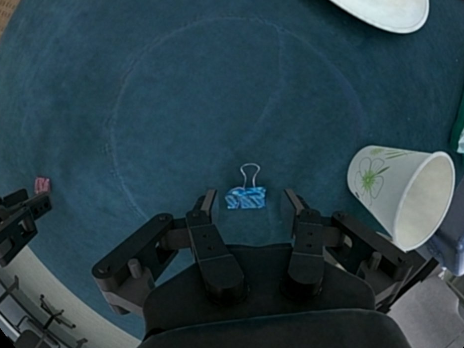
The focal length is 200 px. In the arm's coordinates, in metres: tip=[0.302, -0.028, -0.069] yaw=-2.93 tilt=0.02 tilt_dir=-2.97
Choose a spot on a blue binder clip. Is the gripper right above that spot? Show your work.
Blue binder clip: pixel (232, 200)
Spot straight below the gripper: (249, 198)
Error right in the image ≈ -0.014 m
Error up in the image ≈ -0.003 m
Image right, in the arm's axes = (cos(yaw), sin(yaw)) = (cos(-2.93), sin(-2.93)) = (-0.978, -0.210)
Image up, in the arm's axes = (-sin(yaw), cos(yaw)) = (0.210, -0.978)
Move = error right × image right + error up × image up = -0.014 × (-0.978, -0.210) + (-0.003) × (0.210, -0.978) = (0.013, 0.006) m
New position = tip + move = (0.302, -0.028) + (0.013, 0.006) = (0.315, -0.022) m
Length of the move = √(0.013² + 0.006²) = 0.014 m
Lined up (within 0.02 m)? 0.014 < 0.02, so yes
